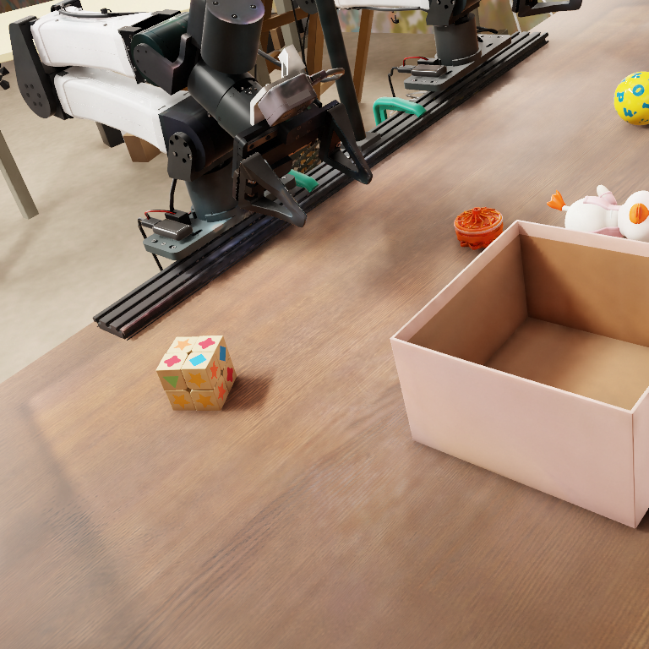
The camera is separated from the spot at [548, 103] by 116 cm.
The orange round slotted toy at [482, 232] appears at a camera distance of 86 cm.
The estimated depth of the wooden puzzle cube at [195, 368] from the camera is 73 cm.
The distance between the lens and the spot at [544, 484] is 58 cm.
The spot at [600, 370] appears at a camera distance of 68 cm.
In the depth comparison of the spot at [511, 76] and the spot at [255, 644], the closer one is the spot at [255, 644].
